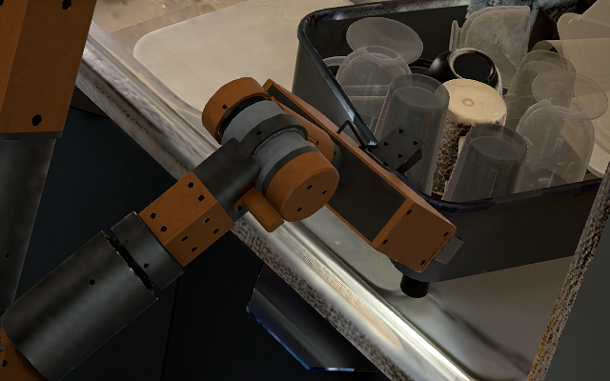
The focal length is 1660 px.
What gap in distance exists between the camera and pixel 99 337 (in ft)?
3.41

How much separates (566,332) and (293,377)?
1.244 ft

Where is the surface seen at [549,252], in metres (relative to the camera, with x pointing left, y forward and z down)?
(-0.212, 1.441, 0.054)

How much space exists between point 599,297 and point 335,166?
21.5cm

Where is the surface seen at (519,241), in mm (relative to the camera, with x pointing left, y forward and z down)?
(-183, 1411, 43)

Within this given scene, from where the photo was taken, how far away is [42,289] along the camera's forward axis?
103.8cm

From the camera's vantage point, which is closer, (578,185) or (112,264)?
(112,264)

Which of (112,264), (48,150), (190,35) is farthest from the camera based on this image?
(190,35)

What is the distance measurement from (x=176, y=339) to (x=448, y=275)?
0.39 meters

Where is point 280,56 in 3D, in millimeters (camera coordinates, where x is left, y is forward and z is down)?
(26, 1781, -144)

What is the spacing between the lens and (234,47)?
1780mm

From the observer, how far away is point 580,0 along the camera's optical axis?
5.450 ft

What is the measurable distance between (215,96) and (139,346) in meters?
0.73

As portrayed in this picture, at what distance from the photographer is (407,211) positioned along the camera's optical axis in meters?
1.16

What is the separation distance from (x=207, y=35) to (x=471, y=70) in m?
0.37

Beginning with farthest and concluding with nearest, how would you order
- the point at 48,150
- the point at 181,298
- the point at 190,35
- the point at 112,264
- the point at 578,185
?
1. the point at 190,35
2. the point at 181,298
3. the point at 578,185
4. the point at 112,264
5. the point at 48,150

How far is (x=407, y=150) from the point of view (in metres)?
1.26

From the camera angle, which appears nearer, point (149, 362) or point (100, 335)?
point (100, 335)

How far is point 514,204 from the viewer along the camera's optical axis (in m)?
1.36

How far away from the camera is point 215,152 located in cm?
105.3

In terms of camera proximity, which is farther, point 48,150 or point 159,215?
point 159,215

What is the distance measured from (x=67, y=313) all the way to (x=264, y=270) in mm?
504

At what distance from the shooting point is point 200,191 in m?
1.04
